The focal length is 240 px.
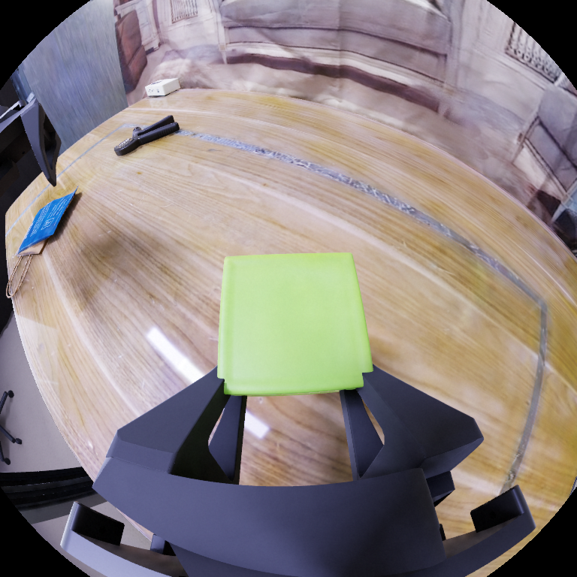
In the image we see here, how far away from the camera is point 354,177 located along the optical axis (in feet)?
1.004

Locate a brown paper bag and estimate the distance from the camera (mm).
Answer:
(39, 249), 254 mm

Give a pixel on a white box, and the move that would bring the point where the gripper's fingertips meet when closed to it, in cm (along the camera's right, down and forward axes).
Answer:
(155, 89), offset (-46.9, -73.1, 43.6)

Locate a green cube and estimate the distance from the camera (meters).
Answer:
[267, 345], 0.080 meters

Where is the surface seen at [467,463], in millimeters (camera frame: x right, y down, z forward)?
(171, 168, 141)

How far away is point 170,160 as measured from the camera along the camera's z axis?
1.117 ft

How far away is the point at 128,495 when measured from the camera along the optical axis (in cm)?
2.8

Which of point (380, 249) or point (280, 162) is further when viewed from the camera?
point (280, 162)

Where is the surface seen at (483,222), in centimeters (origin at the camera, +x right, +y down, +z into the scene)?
(30.2, -10.3, 27.8)

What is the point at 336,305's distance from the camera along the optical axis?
0.087 m

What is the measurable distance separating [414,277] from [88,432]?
38.1 cm

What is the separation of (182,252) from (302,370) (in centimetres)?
22.2

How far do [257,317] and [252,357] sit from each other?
0.58 inches

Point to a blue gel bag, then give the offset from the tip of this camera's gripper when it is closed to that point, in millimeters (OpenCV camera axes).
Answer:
(37, 229), offset (-469, -141, 150)

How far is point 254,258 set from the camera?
0.096 meters

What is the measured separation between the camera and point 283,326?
0.274ft

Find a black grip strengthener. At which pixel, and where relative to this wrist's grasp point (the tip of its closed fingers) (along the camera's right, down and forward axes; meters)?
(157, 130), offset (-0.271, -0.356, 0.254)

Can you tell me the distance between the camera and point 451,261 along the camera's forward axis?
0.796ft

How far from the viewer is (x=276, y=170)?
1.022ft

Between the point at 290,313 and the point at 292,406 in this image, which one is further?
the point at 292,406

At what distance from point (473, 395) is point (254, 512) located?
24.6 cm

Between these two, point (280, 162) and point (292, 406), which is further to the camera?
point (280, 162)
